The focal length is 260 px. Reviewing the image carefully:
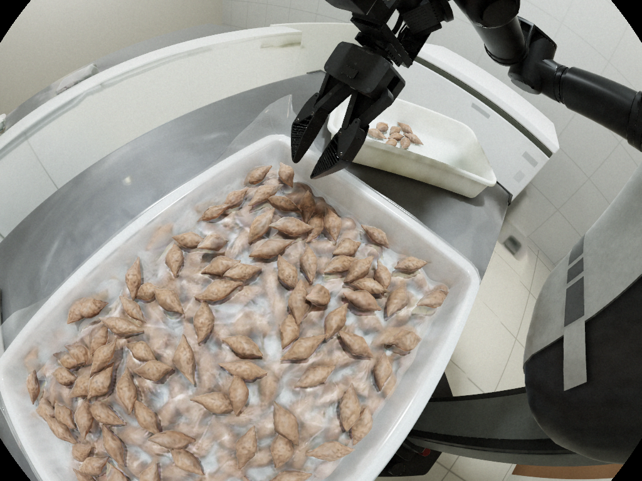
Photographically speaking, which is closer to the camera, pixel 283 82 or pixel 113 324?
pixel 113 324

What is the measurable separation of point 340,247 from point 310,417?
0.701 feet

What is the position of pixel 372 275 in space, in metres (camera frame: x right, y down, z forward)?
(0.071, 0.049, 0.350)

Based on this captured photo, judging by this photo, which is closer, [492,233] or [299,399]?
[299,399]

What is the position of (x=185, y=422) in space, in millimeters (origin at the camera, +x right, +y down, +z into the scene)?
(-149, 200, 209)

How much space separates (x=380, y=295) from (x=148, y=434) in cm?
34.2

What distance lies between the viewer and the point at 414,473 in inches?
24.80

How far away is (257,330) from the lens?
286 mm

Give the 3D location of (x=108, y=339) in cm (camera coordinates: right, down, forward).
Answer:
(-26.9, 12.5, 23.4)

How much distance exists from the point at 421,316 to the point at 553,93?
46.4cm

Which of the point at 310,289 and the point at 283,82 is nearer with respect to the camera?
the point at 310,289

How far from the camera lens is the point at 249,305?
0.31 m

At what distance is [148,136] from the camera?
46.7 centimetres

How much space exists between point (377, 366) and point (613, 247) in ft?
0.90

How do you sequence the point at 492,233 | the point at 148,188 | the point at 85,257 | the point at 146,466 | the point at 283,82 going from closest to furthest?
the point at 146,466
the point at 85,257
the point at 148,188
the point at 492,233
the point at 283,82

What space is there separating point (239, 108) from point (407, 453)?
1.18 m

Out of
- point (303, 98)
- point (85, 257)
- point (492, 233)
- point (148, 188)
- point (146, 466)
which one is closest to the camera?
point (146, 466)

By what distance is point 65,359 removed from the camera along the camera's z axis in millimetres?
185

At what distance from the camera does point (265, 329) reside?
28.7cm

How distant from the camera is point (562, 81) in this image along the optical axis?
242mm

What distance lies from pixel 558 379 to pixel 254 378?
289 millimetres

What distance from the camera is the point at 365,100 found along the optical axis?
265mm

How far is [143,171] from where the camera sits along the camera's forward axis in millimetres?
411
